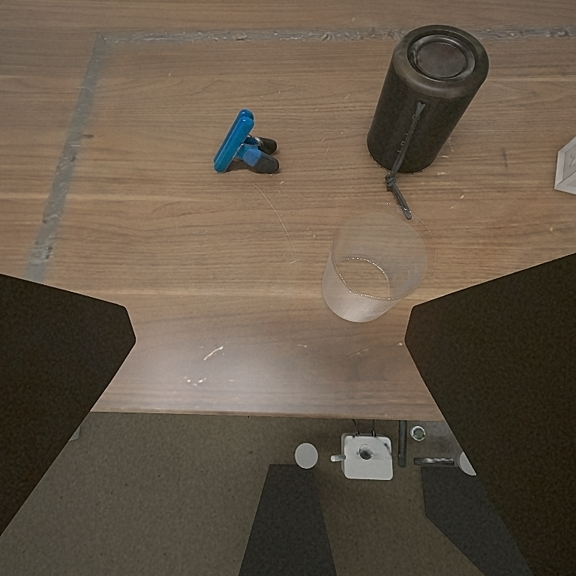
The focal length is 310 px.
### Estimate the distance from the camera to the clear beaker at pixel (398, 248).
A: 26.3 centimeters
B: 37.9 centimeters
A

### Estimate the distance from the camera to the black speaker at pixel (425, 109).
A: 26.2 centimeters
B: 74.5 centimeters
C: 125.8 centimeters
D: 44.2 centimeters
A

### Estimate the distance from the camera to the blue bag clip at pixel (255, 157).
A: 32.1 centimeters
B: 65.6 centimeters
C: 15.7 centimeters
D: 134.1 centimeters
A

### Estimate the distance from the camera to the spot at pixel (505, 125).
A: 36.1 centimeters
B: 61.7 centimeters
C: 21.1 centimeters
A

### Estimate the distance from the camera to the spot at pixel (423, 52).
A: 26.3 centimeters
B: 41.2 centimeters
A

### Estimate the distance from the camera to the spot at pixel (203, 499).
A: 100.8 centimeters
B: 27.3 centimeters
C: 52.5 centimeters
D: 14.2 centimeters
A

